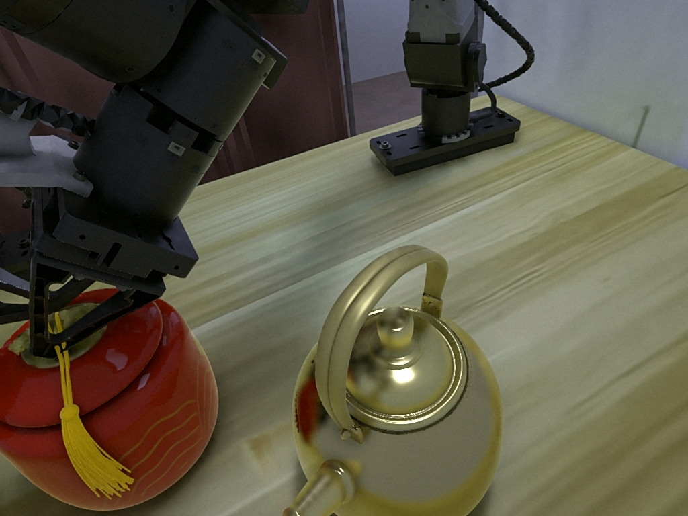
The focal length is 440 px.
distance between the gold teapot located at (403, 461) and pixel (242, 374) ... 196 mm
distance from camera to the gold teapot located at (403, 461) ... 210 mm
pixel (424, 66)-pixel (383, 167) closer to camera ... pixel (424, 66)
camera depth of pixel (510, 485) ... 283 mm
